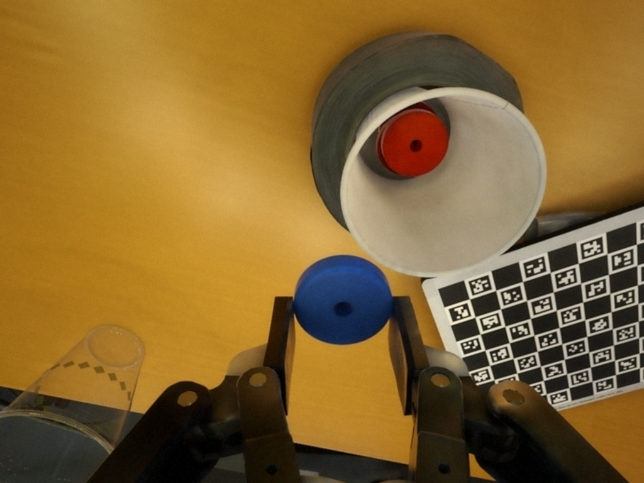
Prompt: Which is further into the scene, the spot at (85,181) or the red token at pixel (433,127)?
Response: the spot at (85,181)

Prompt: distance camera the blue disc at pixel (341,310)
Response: ~0.164 meters

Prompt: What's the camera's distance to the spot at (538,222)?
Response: ~0.306 meters

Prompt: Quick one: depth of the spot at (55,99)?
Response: ~0.276 meters

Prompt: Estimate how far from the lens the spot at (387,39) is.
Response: ~0.241 meters

